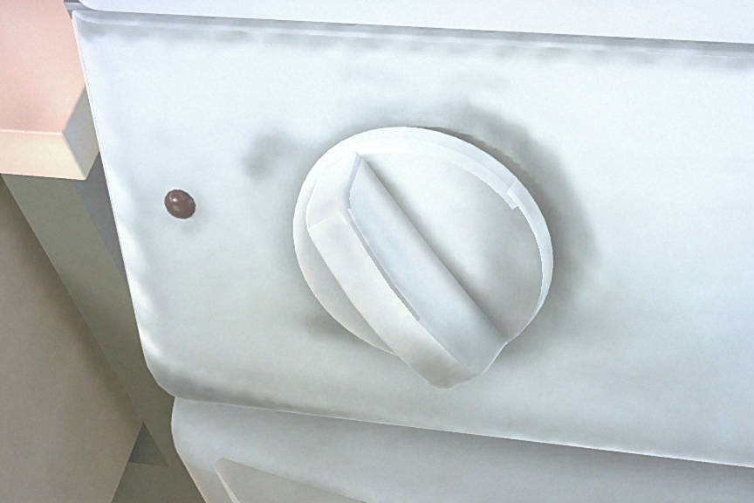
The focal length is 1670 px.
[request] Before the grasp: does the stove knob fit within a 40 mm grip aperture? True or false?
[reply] False
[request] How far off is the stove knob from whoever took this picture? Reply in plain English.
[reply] Relative to the camera, the stove knob sits at a depth of 337 mm.
